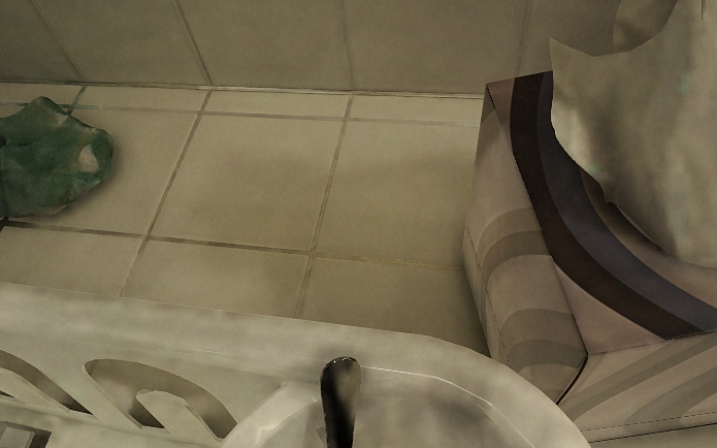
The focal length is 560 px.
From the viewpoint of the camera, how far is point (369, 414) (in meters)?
0.191

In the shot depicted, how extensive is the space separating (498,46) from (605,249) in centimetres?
22.0

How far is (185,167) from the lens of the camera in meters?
0.387

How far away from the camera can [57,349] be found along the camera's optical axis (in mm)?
202

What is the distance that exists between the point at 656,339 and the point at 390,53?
270 mm

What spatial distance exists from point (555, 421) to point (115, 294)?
26.8 cm

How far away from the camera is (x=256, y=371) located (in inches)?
7.22

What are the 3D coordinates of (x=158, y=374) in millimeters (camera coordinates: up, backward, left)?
(-82, -303, 110)

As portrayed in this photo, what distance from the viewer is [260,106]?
0.412 m

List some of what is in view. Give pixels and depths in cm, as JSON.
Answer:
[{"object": "green cloth", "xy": [26, 171], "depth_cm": 37.6}, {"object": "white dish rack", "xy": [418, 426], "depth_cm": 19.2}, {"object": "white tissue", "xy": [699, 90], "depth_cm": 13.9}]

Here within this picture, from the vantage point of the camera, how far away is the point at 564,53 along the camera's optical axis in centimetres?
17.5

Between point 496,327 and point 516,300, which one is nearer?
point 516,300

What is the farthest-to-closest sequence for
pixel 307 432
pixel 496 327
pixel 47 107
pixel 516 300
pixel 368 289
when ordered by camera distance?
1. pixel 47 107
2. pixel 368 289
3. pixel 496 327
4. pixel 516 300
5. pixel 307 432

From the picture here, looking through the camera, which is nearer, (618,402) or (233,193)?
(618,402)

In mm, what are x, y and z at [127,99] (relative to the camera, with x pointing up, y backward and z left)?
(96, -434, 180)

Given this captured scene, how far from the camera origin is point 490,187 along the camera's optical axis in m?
0.237

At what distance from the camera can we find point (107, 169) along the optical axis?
0.382 m
